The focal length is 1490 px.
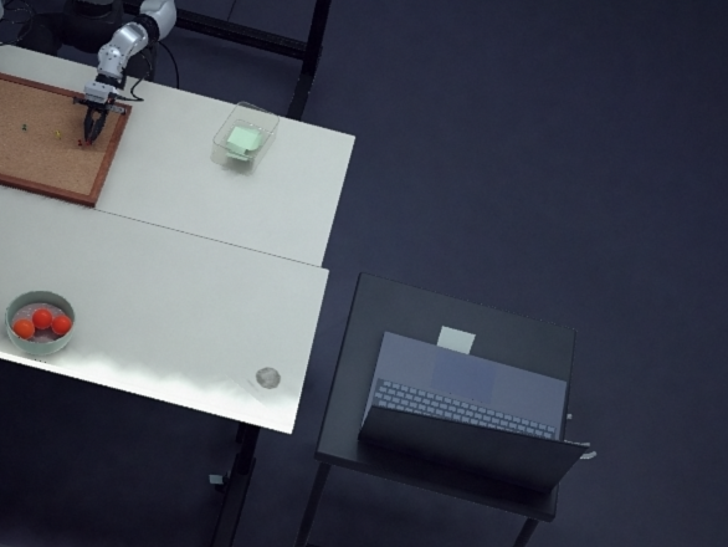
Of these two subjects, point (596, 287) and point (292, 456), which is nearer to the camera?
point (292, 456)

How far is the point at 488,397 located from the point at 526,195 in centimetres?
139.6

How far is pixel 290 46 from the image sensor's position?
4.439m

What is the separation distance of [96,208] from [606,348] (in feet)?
5.370

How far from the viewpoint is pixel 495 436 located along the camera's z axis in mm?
2793

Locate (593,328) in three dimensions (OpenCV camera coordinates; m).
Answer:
(0.632, 0.153, 4.129)

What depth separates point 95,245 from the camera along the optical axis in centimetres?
298.0

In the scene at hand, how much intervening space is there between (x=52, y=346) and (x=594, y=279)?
76.51 inches

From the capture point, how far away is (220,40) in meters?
4.585

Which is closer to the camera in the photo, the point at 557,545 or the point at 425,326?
the point at 425,326

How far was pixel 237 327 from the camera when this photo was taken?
9.570 feet

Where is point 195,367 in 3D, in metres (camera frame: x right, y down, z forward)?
(-0.320, 0.178, 2.836)

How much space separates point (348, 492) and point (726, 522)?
3.198ft

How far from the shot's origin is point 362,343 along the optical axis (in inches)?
124.76

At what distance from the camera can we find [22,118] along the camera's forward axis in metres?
3.143

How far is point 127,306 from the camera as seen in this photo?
2898mm

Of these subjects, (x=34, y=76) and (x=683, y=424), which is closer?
(x=34, y=76)
